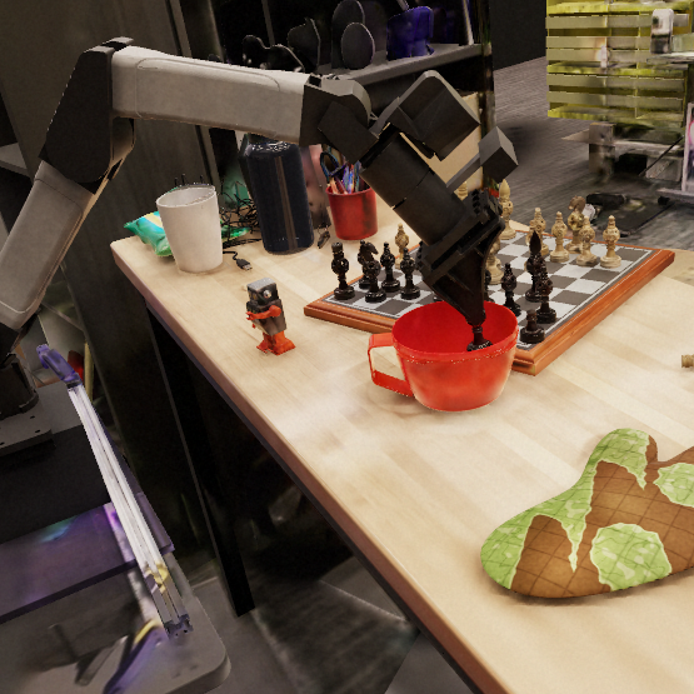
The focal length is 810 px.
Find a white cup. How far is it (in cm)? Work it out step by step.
Location: (191, 214)
Endpoints: (183, 185), (200, 272)
Span in pixels = sqrt((200 - 183)^2 + (272 - 185)^2) = 89 px
Actual span: about 15.3 cm
Distance = focal length * actual span / span in pixels = 810 * 15.3 / 89 = 139.2 cm
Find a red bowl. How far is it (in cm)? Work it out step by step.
Location: (455, 370)
Endpoints: (367, 356), (513, 356)
Span in pixels = 513 - 367 = 146 px
Actual span: about 16.3 cm
Distance = focal length * actual span / span in pixels = 810 * 16.3 / 146 = 90.4 cm
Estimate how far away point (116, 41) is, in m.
0.78
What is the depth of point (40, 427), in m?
0.94
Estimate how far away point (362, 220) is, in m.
1.38
